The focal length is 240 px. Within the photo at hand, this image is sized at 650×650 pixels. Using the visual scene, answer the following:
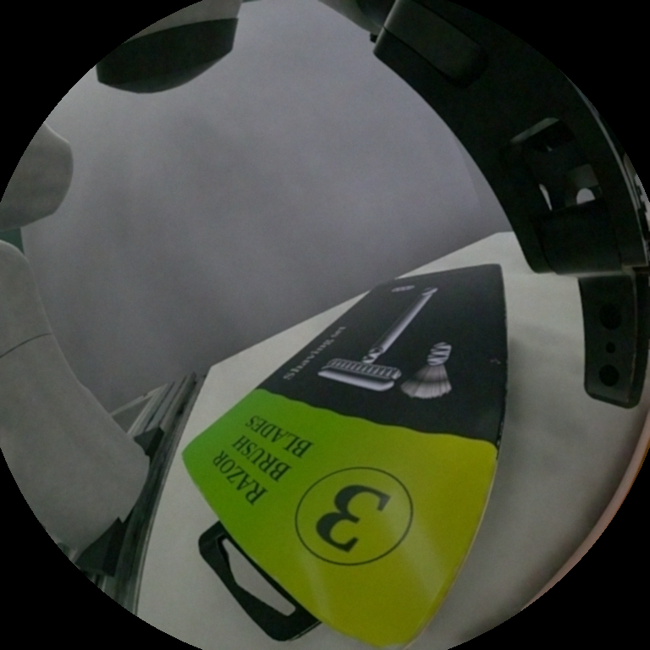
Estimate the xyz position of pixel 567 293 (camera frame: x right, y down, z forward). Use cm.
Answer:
(22.5, -3.0, 13.9)

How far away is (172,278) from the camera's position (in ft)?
1.138

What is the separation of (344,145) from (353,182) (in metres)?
0.084

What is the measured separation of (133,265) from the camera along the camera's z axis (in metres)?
0.319

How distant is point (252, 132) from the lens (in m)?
0.322

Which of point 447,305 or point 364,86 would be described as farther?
point 364,86

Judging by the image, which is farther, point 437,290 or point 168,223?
point 168,223

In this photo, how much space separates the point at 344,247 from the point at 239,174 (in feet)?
0.756

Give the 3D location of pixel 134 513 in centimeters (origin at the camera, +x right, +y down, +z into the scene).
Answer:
(-15.9, 15.7, 10.8)

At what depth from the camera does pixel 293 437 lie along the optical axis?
0.065m

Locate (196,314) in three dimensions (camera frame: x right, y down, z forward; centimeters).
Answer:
(-22.1, -1.8, 37.2)

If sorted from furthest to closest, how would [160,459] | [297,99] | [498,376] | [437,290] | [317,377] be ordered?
[297,99] > [160,459] > [437,290] > [317,377] > [498,376]

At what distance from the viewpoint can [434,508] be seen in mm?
31

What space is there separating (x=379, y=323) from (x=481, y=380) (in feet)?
0.213

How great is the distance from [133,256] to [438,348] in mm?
466

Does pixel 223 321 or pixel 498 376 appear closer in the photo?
pixel 498 376

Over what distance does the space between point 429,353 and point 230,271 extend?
0.368m

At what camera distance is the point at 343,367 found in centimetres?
9.2

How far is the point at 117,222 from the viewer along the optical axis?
29.0 cm

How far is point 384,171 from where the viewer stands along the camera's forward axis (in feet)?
1.319

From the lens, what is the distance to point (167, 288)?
1.140ft

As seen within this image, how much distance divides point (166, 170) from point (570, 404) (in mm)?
561

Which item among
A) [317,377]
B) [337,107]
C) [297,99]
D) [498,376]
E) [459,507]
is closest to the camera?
[459,507]
